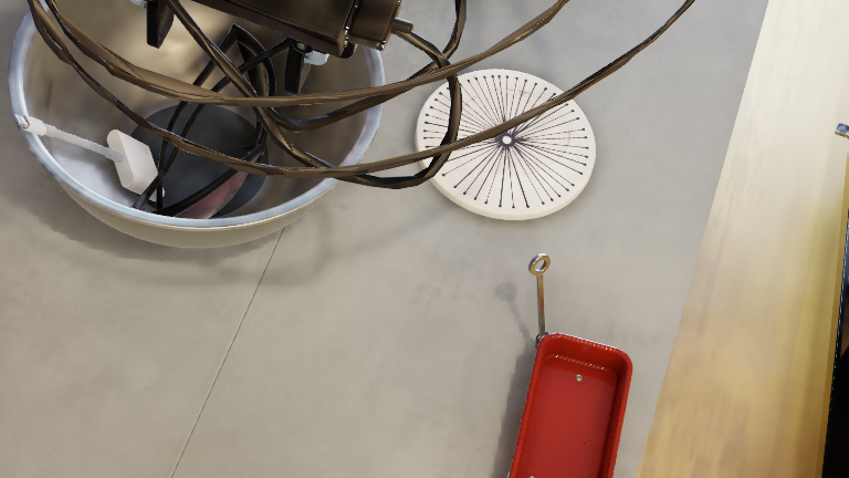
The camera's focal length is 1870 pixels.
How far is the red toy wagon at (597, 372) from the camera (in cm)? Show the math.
Physical size ≈ 5.1 cm
Endpoints: (533, 366), (632, 376)
Apparent size = √((632 - 533)² + (376 - 366)²) = 100 px
Depth = focal length × physical size / apparent size = 1870 × 5.1 / 100 = 95.4 cm
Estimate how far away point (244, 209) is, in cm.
102.3
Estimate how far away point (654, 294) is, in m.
1.027
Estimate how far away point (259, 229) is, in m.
0.952
